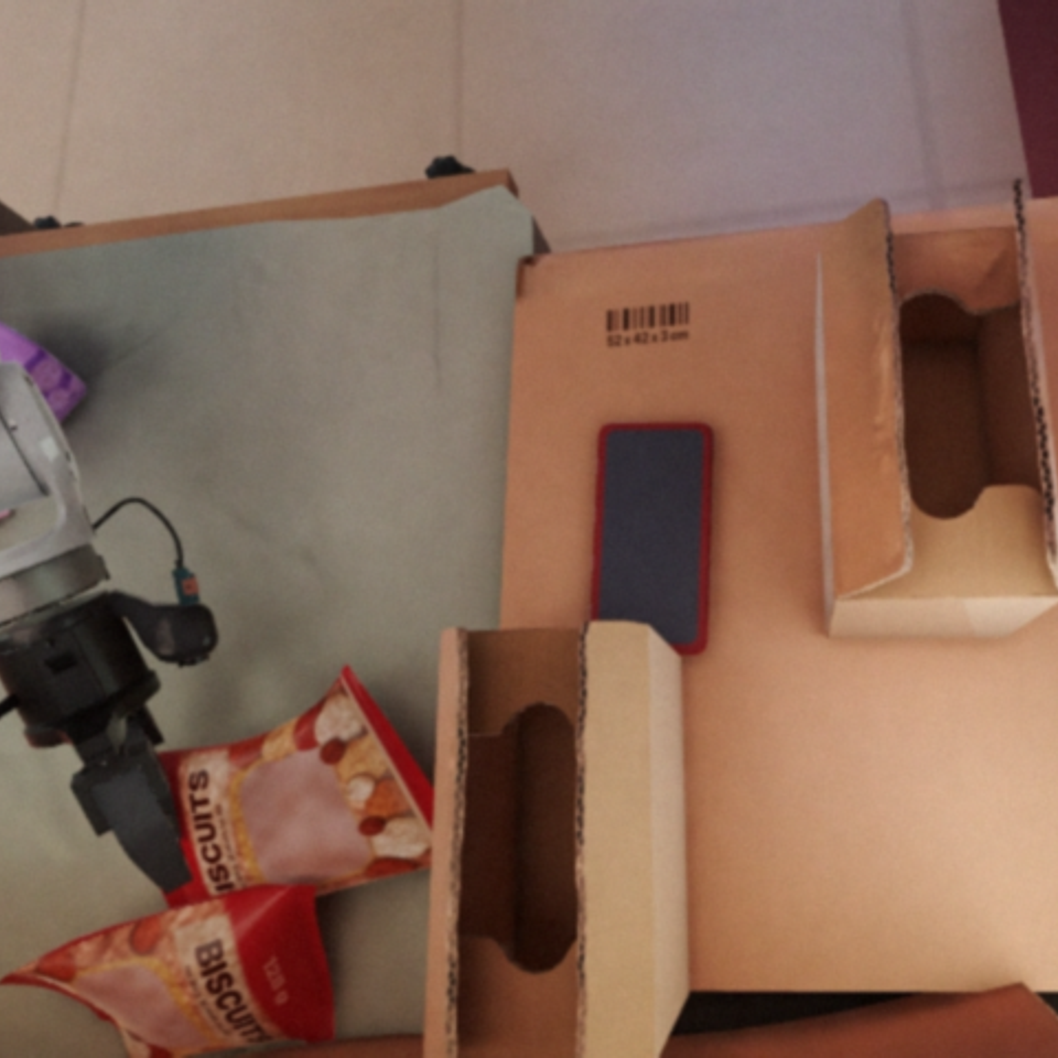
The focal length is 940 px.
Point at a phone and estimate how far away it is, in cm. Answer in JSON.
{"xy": [673, 516], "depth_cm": 63.2}
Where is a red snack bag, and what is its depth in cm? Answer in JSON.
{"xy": [250, 957], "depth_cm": 58.5}
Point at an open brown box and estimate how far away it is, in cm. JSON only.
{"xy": [924, 353], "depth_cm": 63.4}
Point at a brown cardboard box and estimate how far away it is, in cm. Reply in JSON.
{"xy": [527, 721], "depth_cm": 61.4}
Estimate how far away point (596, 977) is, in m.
0.401
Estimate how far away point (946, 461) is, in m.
0.613
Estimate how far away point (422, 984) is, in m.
0.621
